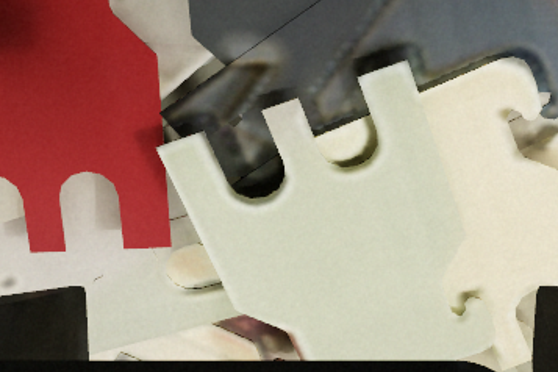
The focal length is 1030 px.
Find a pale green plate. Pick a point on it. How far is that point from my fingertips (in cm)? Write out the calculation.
Where the fingertips would meet: pixel (310, 326), depth ≈ 16.0 cm
Pale green plate: pixel (377, 299), depth ≈ 23.5 cm
Ahead = object depth - fingertip depth = 23.5 - 16.0 = 7.5 cm
Right of the fingertips ≈ 1.8 cm
Down from the fingertips ≈ 1.1 cm
Distance = √(ahead² + right² + down²) = √(7.5² + 1.8² + 1.1²) = 7.8 cm
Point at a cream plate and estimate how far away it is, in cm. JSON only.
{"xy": [535, 225], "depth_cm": 23.1}
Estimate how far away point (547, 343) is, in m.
0.15
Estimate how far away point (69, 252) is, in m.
0.23
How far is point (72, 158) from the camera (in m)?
0.22
